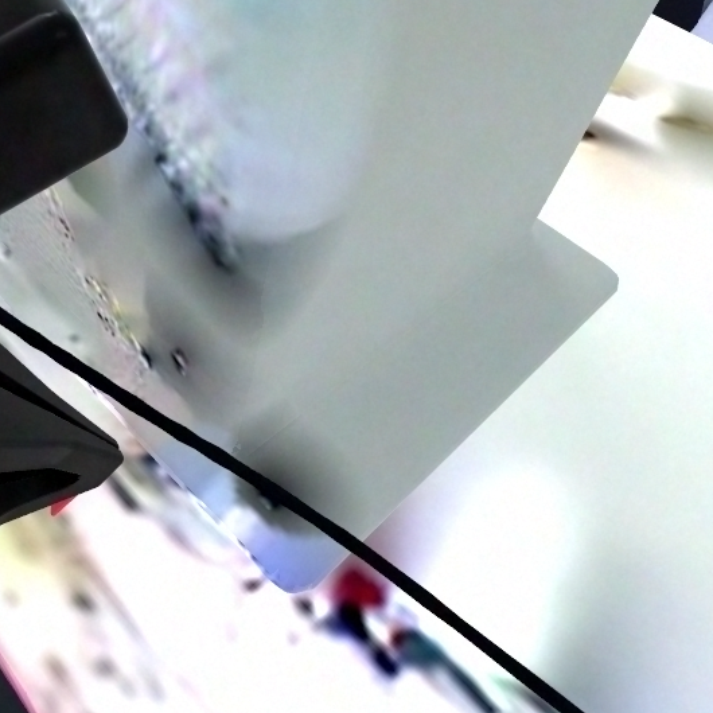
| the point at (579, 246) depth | 35 cm |
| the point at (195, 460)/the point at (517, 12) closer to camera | the point at (517, 12) |
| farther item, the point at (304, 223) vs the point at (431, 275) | the point at (431, 275) |
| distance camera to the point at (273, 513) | 21 cm |
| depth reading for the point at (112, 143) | 10 cm |
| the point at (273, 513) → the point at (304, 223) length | 10 cm |
